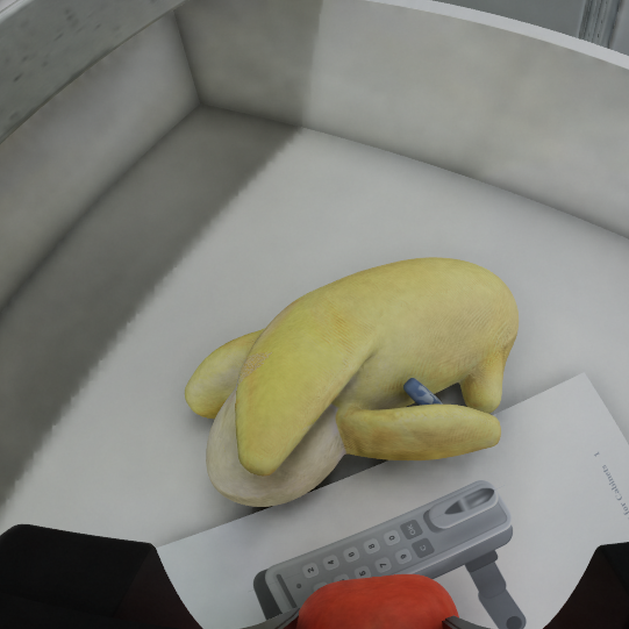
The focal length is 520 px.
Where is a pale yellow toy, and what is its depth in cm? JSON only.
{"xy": [258, 385], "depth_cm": 14.2}
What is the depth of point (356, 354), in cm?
15.3
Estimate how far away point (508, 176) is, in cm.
25.8
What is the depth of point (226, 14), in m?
0.242
